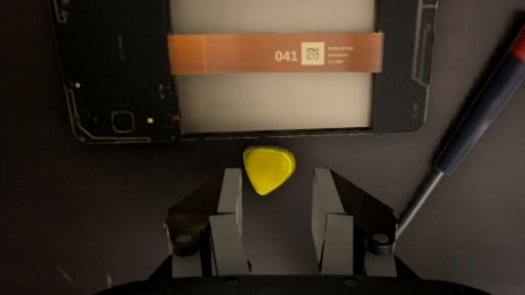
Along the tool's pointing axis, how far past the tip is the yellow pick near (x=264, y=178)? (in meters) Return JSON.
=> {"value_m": 0.035}
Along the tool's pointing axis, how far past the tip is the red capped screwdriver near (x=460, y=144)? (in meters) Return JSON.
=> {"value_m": 0.029}
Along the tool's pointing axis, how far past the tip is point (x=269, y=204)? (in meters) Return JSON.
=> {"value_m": 0.038}
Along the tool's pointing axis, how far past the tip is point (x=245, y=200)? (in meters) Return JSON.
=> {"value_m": 0.038}
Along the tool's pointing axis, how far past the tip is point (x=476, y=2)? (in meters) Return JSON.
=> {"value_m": 0.039}
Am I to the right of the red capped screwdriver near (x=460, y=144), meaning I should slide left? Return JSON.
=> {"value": false}
